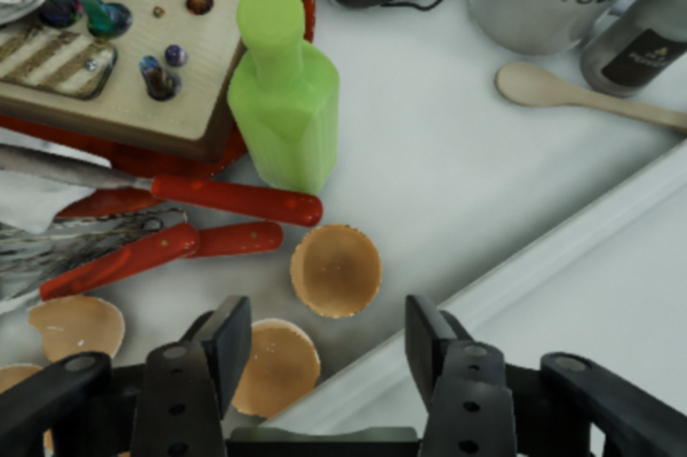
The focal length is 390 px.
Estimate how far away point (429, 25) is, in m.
0.261
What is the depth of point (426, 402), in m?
0.103
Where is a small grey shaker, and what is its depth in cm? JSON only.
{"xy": [639, 42], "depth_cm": 21.0}
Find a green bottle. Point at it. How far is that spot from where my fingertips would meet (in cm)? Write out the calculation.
Where the fingertips would meet: pixel (326, 315), depth ≈ 13.9 cm
Green bottle: pixel (277, 107), depth ≈ 14.5 cm
Forward = object depth − fingertip depth = 14.5 − 13.9 = 0.6 cm
Right of the fingertips ≈ -1.8 cm
Down from the fingertips ≈ -7.6 cm
Distance = √(forward² + right² + down²) = √(0.6² + (-1.8)² + (-7.6)²) = 7.8 cm
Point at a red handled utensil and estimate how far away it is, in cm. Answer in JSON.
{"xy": [202, 192], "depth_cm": 19.8}
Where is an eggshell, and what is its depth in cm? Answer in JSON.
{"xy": [347, 279], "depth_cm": 21.6}
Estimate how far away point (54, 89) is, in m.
0.188
